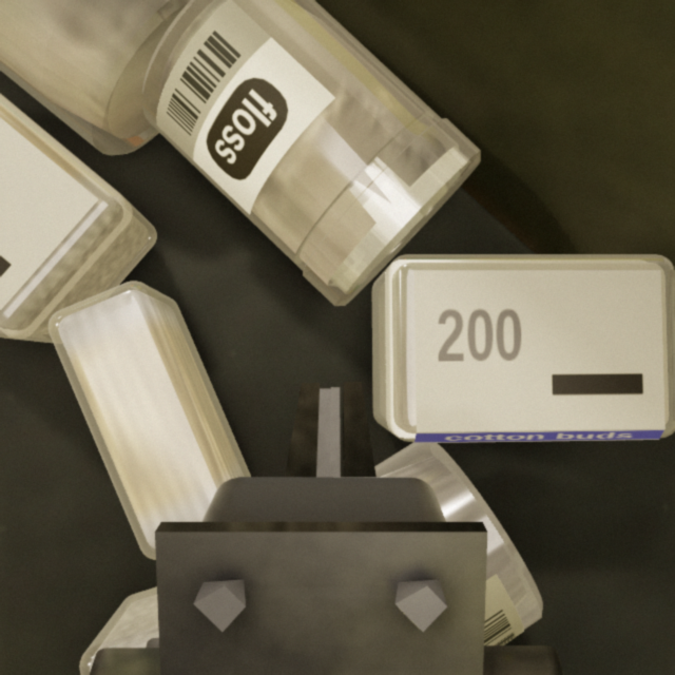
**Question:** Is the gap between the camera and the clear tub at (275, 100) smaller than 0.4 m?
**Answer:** Yes.

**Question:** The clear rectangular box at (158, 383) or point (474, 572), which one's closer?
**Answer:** Point (474, 572).

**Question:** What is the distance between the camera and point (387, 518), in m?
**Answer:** About 0.062 m.

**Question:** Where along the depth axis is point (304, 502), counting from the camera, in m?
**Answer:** About 0.066 m.

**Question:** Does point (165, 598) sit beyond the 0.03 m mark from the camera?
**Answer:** Yes.

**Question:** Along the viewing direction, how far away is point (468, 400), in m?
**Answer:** About 0.177 m.

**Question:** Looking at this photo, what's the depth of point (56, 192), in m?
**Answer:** About 0.179 m.

